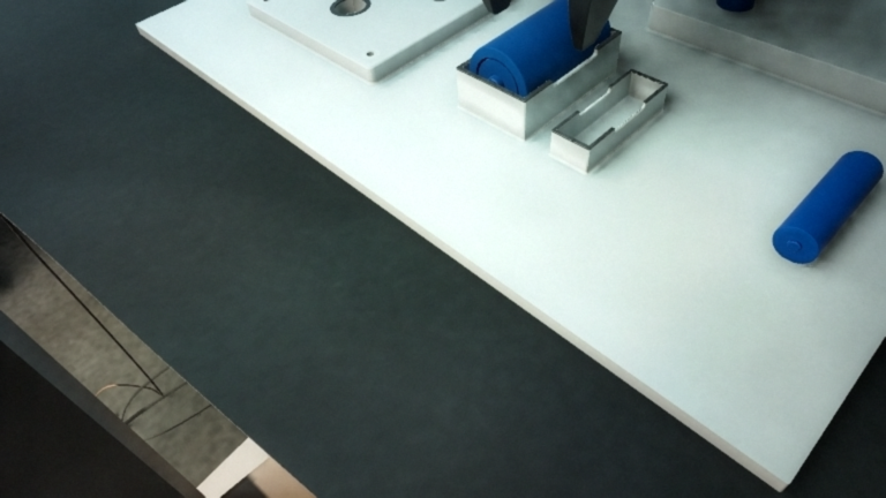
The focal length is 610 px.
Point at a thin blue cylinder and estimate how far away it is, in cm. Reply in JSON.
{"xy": [866, 171], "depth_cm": 20.8}
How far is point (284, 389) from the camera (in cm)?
19.5
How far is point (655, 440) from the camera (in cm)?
17.4
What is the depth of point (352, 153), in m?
0.259
